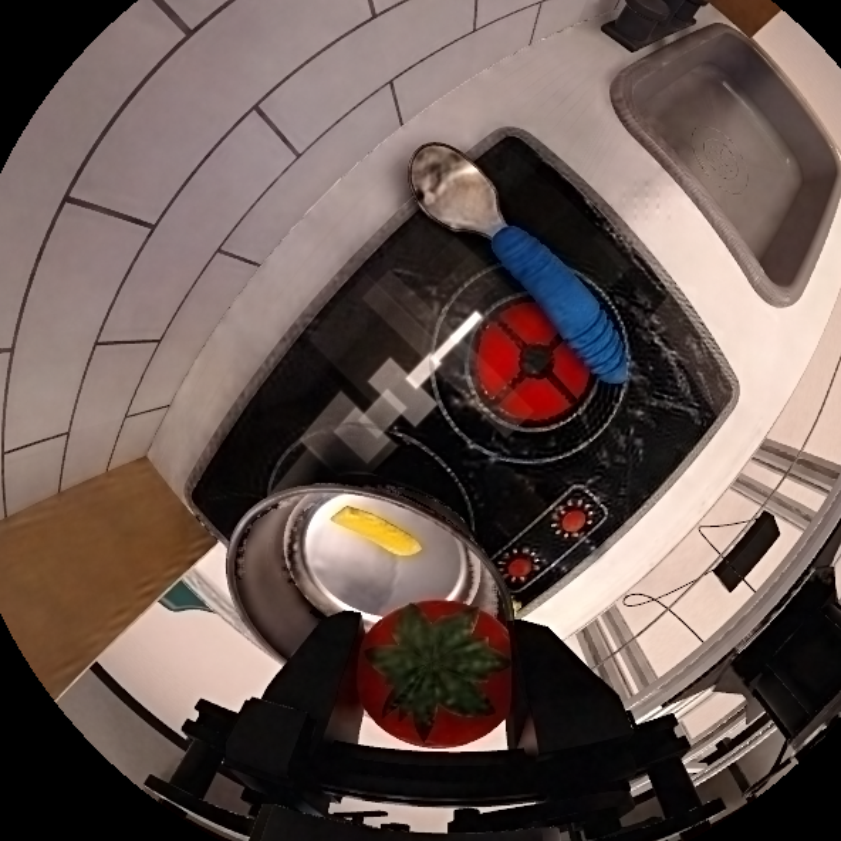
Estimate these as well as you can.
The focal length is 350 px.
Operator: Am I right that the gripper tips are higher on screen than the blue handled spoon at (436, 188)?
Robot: No.
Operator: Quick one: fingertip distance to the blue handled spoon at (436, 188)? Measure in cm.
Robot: 16.5 centimeters.
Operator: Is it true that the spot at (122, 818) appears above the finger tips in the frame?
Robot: No.
